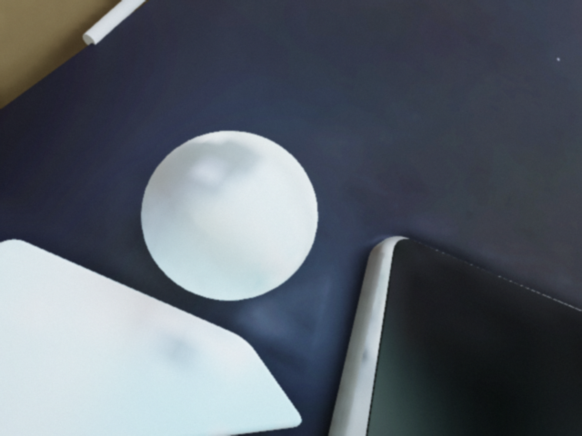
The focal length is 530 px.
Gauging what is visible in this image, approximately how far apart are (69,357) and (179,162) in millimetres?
66

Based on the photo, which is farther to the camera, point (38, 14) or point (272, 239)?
point (38, 14)

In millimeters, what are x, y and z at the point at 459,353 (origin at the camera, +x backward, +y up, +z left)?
(-221, -57, -71)

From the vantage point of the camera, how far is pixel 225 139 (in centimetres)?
16.7

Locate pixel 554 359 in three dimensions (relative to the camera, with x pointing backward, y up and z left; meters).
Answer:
(-0.240, -0.064, -0.120)

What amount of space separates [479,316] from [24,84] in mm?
224

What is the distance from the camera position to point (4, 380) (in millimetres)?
144

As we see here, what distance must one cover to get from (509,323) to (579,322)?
0.044 metres

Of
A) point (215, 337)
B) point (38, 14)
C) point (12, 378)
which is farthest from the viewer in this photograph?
point (38, 14)

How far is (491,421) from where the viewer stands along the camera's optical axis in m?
0.214

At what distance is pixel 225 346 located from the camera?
17.1cm

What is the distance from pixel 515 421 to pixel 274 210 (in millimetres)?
144

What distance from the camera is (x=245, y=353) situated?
0.172 meters

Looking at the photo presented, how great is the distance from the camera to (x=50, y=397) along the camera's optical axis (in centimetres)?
14.7

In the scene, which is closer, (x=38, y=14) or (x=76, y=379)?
(x=76, y=379)

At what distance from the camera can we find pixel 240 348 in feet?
0.566

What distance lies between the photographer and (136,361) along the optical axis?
0.159 meters
